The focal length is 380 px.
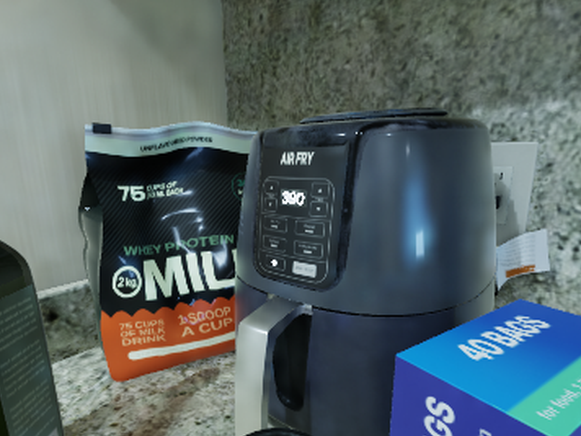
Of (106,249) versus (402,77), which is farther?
(402,77)

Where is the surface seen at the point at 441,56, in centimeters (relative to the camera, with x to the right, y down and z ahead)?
(18.5, -19.7, 49.1)

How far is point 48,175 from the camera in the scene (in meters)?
0.52

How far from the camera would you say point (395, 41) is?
524 millimetres

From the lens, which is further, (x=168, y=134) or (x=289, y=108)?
(x=289, y=108)

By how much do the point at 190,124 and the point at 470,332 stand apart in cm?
44.3

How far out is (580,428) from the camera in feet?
0.49

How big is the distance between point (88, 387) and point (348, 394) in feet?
1.17

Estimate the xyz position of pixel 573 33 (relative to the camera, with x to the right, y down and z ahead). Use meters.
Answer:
(0.285, -0.184, 0.409)

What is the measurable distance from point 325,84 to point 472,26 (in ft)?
0.68

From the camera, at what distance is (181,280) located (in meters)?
0.51

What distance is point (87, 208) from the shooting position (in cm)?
50.8

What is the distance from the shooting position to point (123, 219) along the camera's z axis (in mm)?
467

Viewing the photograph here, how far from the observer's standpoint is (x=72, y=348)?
0.54 m

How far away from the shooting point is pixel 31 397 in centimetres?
30.2

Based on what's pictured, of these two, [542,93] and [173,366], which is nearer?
[542,93]
